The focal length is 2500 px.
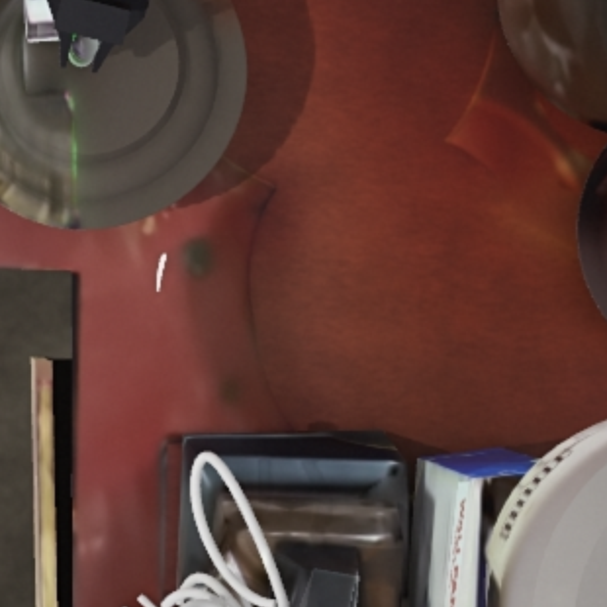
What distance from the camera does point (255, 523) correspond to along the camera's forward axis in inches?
65.12

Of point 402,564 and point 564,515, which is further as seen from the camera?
point 402,564

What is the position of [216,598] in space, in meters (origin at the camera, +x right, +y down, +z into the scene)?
(-0.058, 0.196, 1.666)

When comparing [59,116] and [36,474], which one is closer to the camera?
[59,116]

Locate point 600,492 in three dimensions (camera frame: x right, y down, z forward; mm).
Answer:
(173, 110, 1466)

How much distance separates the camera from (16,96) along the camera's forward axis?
1.661 metres

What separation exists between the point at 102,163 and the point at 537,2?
0.322 m

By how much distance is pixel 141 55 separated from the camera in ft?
5.483

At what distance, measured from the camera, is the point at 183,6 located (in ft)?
5.539

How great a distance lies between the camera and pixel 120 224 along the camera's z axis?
5.559 ft

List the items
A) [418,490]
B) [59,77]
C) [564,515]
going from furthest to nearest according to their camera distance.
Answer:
[418,490] > [59,77] > [564,515]

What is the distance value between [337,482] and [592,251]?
244 mm

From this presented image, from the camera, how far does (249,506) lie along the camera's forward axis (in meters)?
1.657

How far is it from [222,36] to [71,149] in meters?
0.134

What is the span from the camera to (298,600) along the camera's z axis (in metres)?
1.647

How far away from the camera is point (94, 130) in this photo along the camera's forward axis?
166.7 cm

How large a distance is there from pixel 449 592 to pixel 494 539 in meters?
0.079
